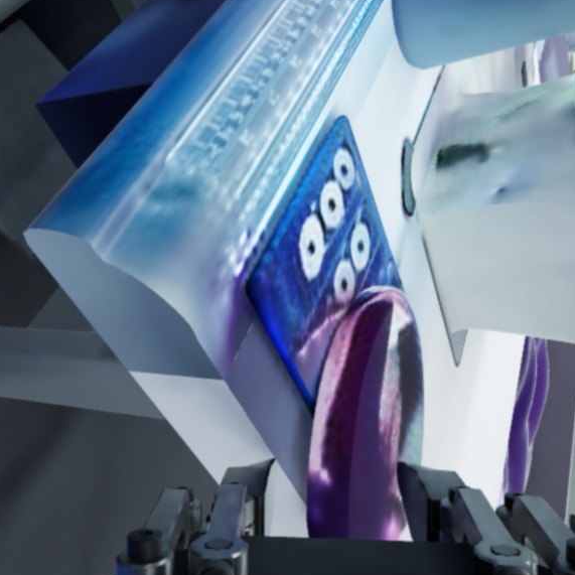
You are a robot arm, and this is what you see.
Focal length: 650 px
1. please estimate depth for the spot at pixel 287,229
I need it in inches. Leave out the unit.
9.2
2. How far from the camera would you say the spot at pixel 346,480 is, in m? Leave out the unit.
0.241
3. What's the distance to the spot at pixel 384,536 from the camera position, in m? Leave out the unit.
0.276
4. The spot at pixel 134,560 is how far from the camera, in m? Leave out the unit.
0.112
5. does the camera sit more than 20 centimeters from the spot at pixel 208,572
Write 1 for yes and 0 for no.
0
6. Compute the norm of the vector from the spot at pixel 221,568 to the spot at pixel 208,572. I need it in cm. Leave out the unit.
0.2
